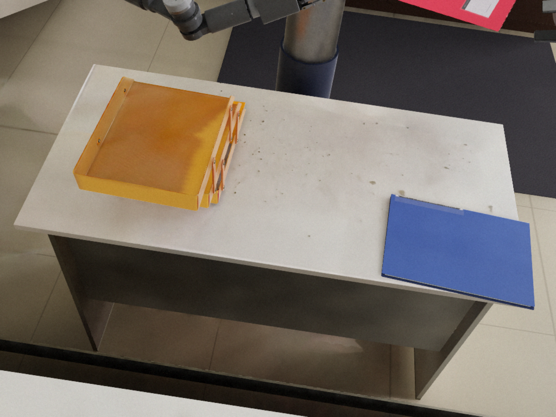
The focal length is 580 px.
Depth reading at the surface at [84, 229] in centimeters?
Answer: It's about 134 centimeters away.
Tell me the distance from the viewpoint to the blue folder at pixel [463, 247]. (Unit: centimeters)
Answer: Estimated at 139 centimeters.
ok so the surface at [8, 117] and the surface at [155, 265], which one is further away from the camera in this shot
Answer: It would be the surface at [8, 117].
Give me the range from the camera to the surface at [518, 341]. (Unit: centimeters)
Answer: Roughly 207 centimeters.
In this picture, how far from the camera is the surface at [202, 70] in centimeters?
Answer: It's about 285 centimeters away.
